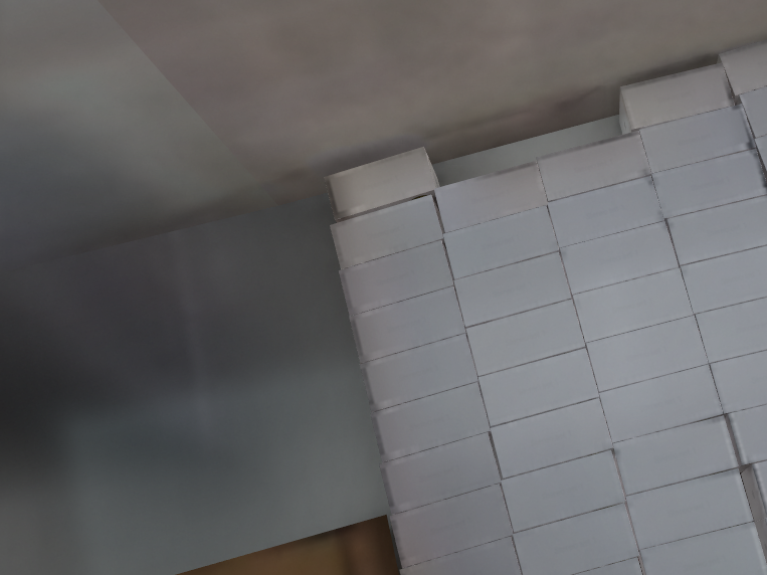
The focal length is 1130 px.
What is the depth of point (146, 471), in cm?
112.0
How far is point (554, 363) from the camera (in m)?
1.027
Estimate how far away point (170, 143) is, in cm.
99.6
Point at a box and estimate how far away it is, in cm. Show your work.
Pixel: (725, 125)
Edge pixels: (645, 152), (749, 125)
Span in pixels = sqrt((749 - 645)^2 + (152 - 125)^2) = 107 px
True span ≈ 10.2 cm
Distance from the camera = focal length * true span / span in pixels = 1130 * 10.2 / 107 = 107.7 cm
